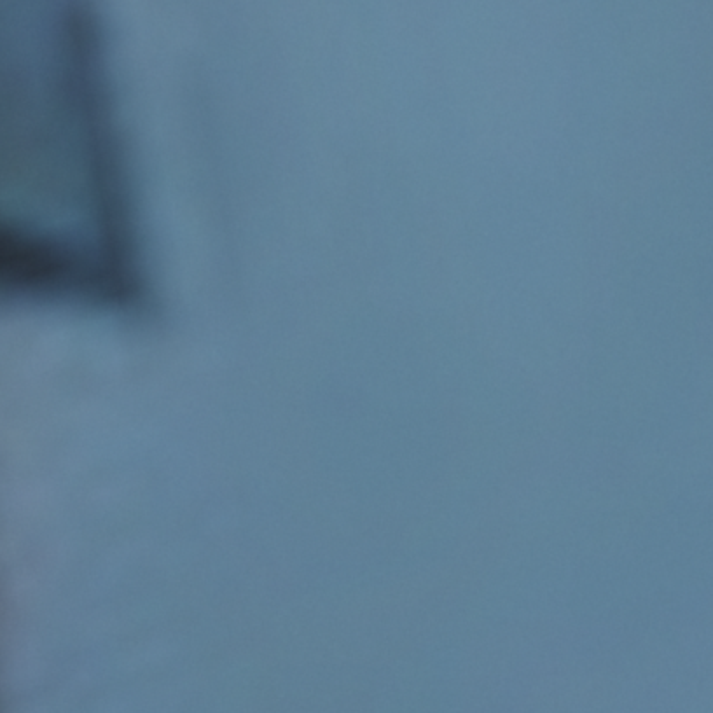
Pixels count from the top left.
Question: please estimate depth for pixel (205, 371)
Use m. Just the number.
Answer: 0.080

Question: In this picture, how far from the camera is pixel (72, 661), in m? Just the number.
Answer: 0.079

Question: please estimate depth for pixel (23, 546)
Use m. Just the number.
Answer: 0.080

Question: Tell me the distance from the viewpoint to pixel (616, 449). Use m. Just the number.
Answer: 0.074

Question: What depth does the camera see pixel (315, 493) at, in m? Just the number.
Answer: 0.077

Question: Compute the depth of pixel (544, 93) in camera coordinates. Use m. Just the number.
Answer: 0.078

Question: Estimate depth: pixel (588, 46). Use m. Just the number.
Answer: 0.078

